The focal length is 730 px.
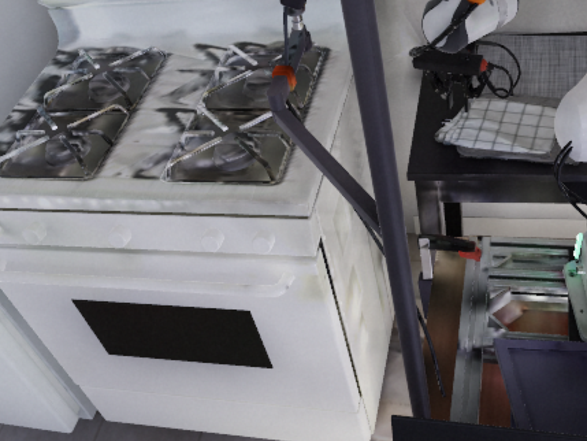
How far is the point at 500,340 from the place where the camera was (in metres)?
1.032

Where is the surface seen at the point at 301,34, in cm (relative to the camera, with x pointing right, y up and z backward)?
(1.3, 28.1, -110.3)

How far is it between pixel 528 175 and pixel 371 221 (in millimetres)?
702

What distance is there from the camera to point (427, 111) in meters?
1.632

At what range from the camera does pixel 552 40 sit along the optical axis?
171.9 centimetres

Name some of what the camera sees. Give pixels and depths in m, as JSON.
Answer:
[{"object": "grey cloth", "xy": [467, 149], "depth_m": 1.505}, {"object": "white checked towel", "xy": [490, 133], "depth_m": 1.513}]

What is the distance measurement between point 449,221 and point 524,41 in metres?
0.653

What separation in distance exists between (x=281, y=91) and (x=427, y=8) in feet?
1.313

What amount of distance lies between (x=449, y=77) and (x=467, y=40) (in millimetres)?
232

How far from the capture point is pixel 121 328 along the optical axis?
5.417ft

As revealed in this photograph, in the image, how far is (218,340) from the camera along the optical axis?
1.595 metres

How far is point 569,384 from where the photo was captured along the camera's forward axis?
967 mm

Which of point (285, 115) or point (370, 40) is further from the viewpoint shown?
point (285, 115)

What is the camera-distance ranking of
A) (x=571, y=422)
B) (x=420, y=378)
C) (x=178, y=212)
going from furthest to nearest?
(x=178, y=212) → (x=420, y=378) → (x=571, y=422)

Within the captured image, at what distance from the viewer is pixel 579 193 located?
1456mm

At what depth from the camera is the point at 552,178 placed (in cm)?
142.6

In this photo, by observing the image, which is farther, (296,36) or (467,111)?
(467,111)

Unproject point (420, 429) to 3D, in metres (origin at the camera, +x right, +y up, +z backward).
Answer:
(0.152, -0.249, -0.861)
